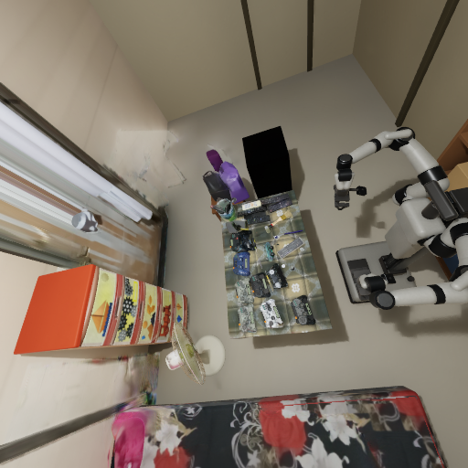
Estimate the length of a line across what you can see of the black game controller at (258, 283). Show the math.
Real size ≈ 14.1 cm
Endpoints: (256, 274), (262, 297)
Size in the image = √((262 − 256)² + (297 − 274)²) = 24 px
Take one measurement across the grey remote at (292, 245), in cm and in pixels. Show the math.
Real size ≈ 17.2 cm
Endpoints: (278, 255), (301, 240)
Size in the image = √((301 − 278)² + (255 − 240)²) = 27 px
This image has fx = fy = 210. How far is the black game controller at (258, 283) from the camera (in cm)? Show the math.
Distance = focal length × real size ÷ size in the image = 210 × 14.1 ÷ 24 = 123.4 cm
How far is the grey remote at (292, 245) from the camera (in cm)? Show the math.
Distance = focal length × real size ÷ size in the image = 210 × 17.2 ÷ 27 = 133.8 cm
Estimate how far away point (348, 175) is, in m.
0.984
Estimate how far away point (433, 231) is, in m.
0.933
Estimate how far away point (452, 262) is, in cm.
165.5
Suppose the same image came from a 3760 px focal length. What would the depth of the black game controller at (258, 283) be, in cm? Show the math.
Distance = focal length × real size ÷ size in the image = 3760 × 14.1 ÷ 24 = 2209.0 cm
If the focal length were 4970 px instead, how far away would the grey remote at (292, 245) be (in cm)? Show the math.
Distance = focal length × real size ÷ size in the image = 4970 × 17.2 ÷ 27 = 3166.1 cm
